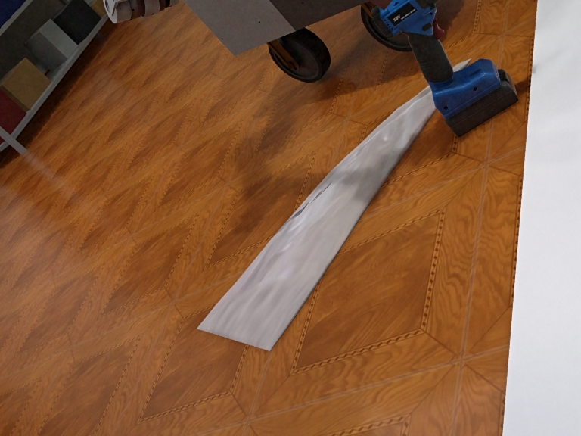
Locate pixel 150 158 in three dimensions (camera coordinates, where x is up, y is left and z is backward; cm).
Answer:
(19.9, 46.8, -277.4)

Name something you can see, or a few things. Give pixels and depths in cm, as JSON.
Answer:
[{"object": "grey sheet", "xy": [265, 297], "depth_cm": 152.6}, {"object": "blue power drill", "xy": [464, 103], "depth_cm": 143.1}]

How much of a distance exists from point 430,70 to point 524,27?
0.297 meters

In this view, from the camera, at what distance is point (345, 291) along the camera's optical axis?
4.554 feet

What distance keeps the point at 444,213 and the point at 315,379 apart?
33.9 centimetres

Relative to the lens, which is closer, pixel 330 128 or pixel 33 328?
pixel 330 128

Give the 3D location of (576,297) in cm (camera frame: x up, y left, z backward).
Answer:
(-9.5, -34.2, -99.1)

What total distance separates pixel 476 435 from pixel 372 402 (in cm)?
19.9

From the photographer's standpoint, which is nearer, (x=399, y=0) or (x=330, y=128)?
(x=399, y=0)

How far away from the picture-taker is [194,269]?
6.183 feet

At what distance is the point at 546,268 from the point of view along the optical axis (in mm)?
1060

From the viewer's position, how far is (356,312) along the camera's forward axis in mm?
1322

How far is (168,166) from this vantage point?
2.577 m

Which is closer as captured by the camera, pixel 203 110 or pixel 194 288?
pixel 194 288

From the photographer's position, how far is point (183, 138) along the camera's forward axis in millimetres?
2675

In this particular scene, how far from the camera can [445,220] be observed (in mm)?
1329

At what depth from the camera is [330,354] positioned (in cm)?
129.1

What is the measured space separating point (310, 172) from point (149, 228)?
66.2 cm
